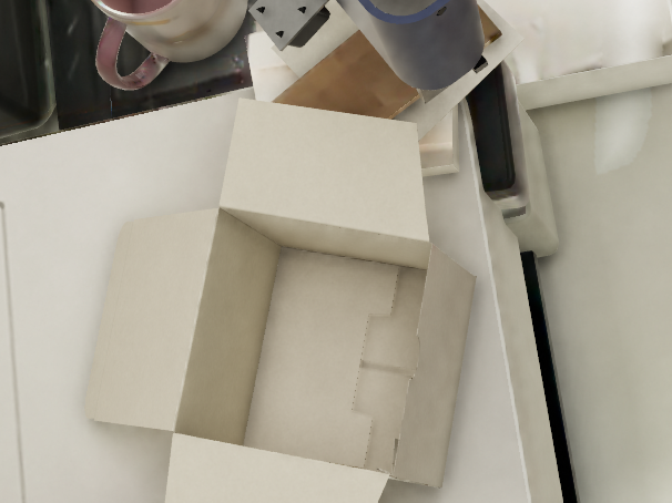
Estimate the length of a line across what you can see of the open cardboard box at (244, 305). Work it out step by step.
Real span ~ 19.8 cm
Endpoints: (108, 283), (465, 341)
Apparent span = sqrt((465 - 108)**2 + (341 - 283)**2) = 362 px
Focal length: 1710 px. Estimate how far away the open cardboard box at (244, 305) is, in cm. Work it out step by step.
Distance = focal length * real span / apparent span = 1710 * 19.8 / 362 = 93.5 cm
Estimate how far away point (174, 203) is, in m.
0.96
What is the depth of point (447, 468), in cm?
86.8
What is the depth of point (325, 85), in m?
0.92
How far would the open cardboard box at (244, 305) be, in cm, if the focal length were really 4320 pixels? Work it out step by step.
Distance = focal length * real span / apparent span = 4320 * 19.8 / 362 = 236.3 cm
